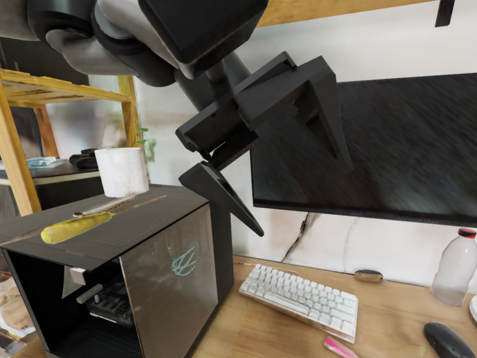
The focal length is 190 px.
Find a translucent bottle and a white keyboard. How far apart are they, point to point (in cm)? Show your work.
Translucent bottle: pixel (462, 267), depth ~ 46.2 cm
White keyboard: pixel (333, 309), depth ~ 45.5 cm
Difference across the image ~ 32.5 cm
Depth difference = 46.2 - 45.5 = 0.7 cm
Total distance = sqrt(difference across the image**2 + depth difference**2) = sqrt(32.5**2 + 0.7**2) = 32.5 cm
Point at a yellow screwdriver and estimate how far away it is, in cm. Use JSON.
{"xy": [50, 237], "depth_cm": 23.3}
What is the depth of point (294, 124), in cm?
40.7
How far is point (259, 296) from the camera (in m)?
0.512
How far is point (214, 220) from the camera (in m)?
0.426
